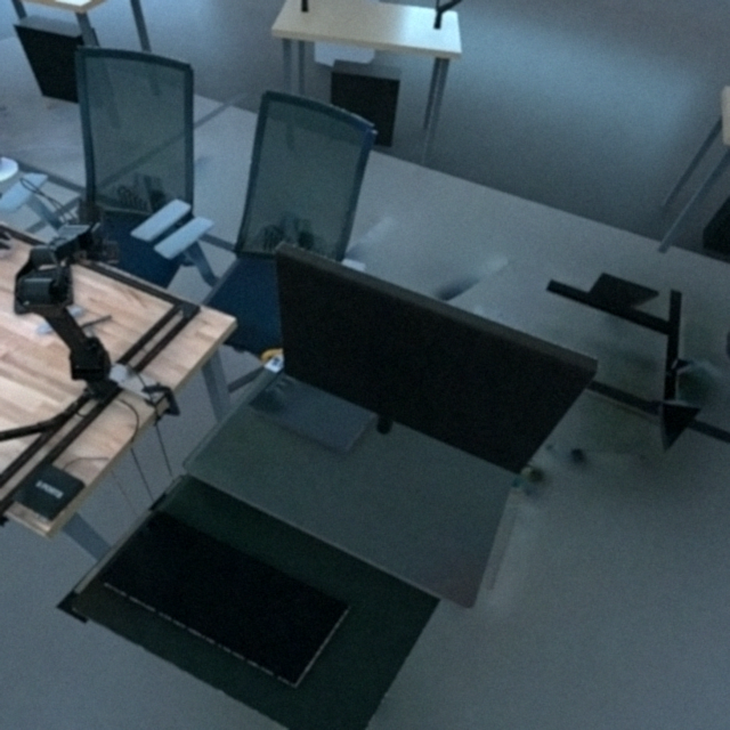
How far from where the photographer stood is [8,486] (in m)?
1.160

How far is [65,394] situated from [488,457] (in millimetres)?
1124

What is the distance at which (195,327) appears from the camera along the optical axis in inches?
59.42

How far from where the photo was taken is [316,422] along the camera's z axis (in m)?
1.137

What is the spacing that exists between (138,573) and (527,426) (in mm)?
808

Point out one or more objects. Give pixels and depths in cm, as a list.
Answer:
- black box (48, 486): 113.9 cm

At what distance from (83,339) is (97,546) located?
0.636 m

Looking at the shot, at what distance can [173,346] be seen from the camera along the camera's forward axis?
1.459 m

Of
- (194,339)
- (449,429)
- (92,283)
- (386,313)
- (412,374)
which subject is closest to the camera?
(386,313)

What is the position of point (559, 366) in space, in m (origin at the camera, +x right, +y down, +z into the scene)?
(0.284, 0.002, 0.712)

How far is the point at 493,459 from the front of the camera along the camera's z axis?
0.950m

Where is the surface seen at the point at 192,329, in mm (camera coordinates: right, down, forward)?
(-533, -111, 1505)

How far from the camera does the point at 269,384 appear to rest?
1.191 m

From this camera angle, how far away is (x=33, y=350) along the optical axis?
140.5 cm

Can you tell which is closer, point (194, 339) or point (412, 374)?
point (412, 374)

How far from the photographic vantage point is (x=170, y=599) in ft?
3.128

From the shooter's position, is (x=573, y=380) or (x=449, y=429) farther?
(x=449, y=429)

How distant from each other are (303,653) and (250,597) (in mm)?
148
